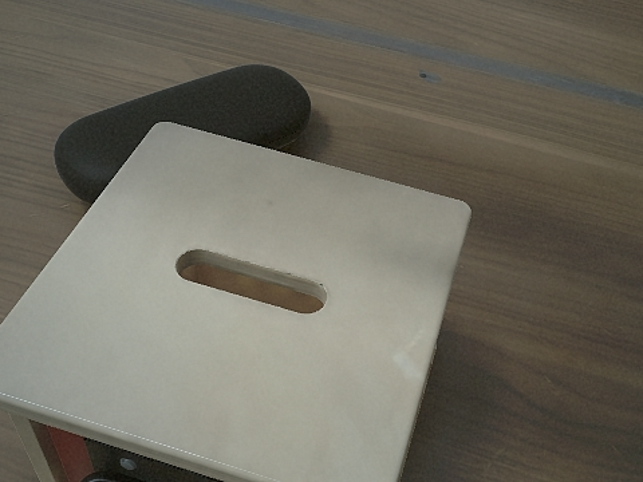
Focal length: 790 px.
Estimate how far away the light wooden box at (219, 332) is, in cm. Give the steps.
Actual size ≈ 14.9 cm
Endpoints: (33, 282), (425, 388)
Size in the image = sqrt((425 - 33)^2 + (388 - 282)^2) = 406 px
Depth = focal length * actual size / size in the image = 790 * 14.9 / 406 = 29.0 cm
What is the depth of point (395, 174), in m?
0.52
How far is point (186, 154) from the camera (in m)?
0.34
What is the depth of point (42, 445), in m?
0.30
